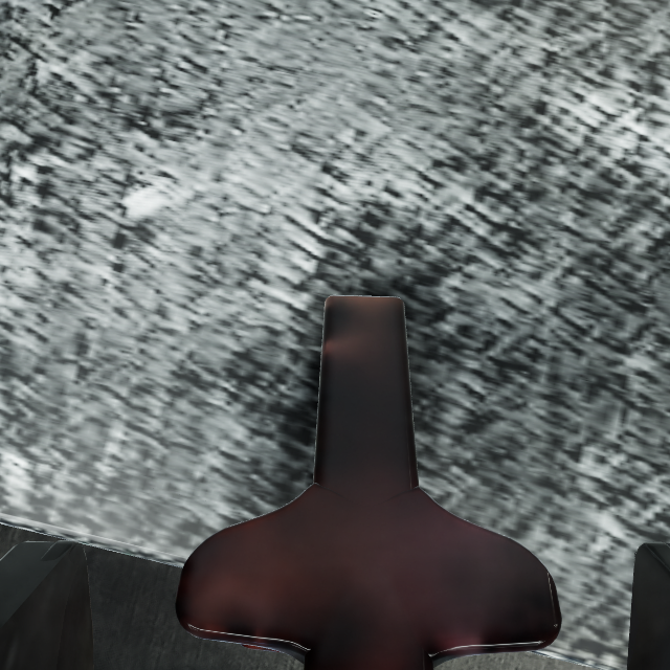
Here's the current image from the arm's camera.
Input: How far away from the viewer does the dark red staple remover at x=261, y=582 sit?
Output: 69 mm or so.
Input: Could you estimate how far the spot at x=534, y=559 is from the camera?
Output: That's 70 mm.
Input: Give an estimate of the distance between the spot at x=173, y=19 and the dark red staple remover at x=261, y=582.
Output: It comes to 96 mm.
